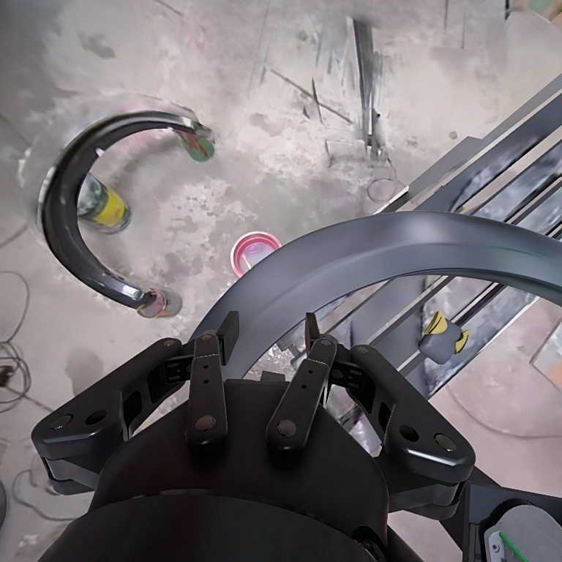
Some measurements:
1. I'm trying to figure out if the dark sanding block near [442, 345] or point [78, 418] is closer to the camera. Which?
point [78, 418]
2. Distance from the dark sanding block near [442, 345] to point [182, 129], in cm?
141.9 cm
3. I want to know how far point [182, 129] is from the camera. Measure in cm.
112.7 cm
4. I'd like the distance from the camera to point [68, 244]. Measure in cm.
100.3 cm
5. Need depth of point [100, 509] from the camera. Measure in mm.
36 mm
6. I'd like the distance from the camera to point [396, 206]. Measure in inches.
22.8 in
